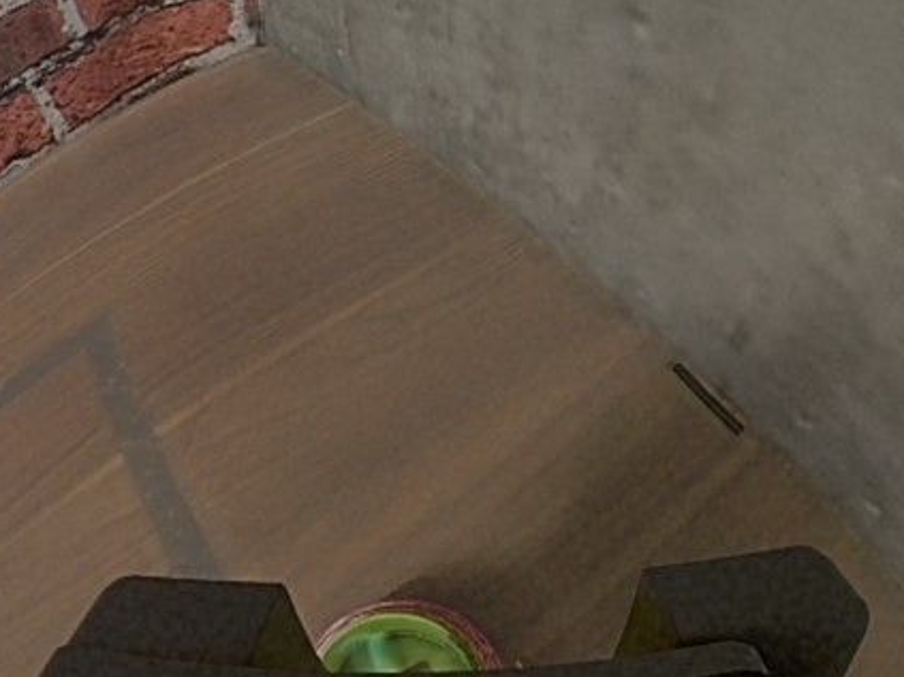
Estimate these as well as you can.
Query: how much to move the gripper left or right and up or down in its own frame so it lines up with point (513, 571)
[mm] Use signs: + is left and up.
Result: (-18, -17)
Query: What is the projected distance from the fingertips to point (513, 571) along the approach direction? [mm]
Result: 65
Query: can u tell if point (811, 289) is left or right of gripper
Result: right
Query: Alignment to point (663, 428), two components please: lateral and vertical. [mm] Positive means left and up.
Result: (-87, 21)
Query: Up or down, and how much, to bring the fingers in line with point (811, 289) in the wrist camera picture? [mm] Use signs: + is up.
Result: 94
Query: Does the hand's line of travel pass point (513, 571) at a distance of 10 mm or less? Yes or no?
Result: no
